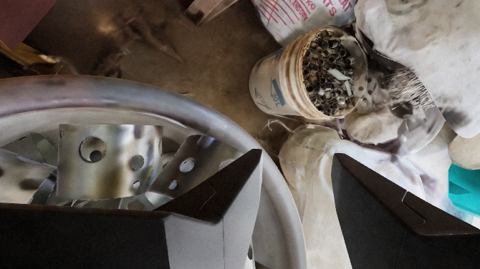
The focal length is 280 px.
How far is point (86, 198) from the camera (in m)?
0.26
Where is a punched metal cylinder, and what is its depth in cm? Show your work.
Position in the image: (94, 180)
Edge pixels: (109, 123), (109, 198)
Apparent size = 198 − 123 = 75 px
Real size ≈ 7.3 cm
Distance from the camera = focal length × real size ÷ apparent size = 280 × 7.3 ÷ 75 = 27.3 cm
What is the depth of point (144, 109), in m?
0.26
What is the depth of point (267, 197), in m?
0.34
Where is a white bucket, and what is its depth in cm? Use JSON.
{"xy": [281, 84], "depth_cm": 88.2}
